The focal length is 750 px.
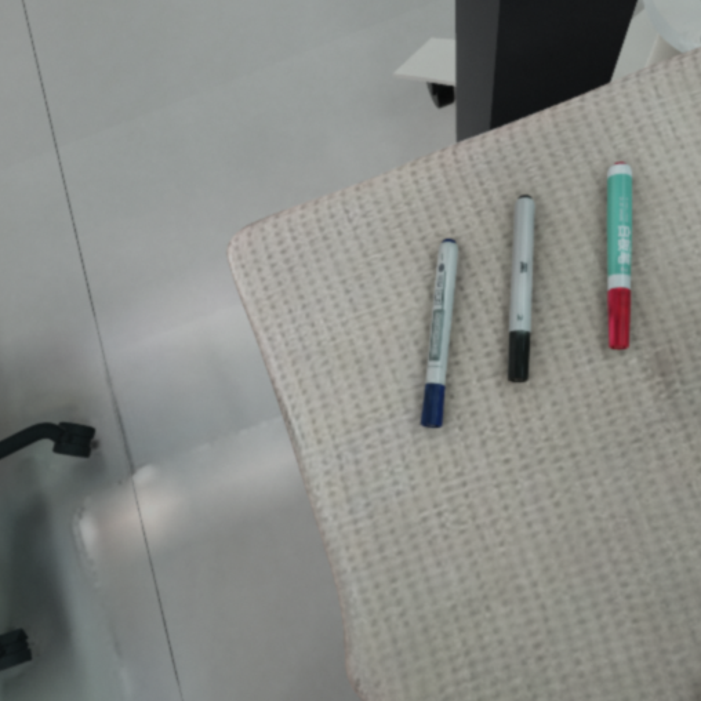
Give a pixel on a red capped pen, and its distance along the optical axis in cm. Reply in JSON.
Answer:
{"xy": [617, 200], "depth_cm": 55.1}

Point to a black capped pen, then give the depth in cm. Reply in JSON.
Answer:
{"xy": [520, 229], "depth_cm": 55.8}

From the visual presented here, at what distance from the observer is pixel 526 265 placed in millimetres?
550

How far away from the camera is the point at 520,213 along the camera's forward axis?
561 mm

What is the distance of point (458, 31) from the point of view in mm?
900

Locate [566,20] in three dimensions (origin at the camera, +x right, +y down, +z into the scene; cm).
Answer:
(20.8, -31.6, 72.4)

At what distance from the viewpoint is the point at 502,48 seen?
742mm

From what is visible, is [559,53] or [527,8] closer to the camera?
[527,8]

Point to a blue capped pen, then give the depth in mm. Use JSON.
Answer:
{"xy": [443, 315], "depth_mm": 550}

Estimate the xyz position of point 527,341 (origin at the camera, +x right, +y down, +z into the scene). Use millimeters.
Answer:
(129, -6, 538)

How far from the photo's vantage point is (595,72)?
2.698ft

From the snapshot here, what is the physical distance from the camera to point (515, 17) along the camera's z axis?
701 millimetres

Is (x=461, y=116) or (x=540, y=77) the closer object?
(x=540, y=77)

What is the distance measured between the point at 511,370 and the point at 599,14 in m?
0.41

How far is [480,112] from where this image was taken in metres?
0.91

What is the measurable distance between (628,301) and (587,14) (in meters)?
0.34

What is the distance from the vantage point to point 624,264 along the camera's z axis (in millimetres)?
539

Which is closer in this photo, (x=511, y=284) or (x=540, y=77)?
(x=511, y=284)

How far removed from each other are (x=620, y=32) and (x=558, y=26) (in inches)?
3.19

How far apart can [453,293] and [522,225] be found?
72 mm
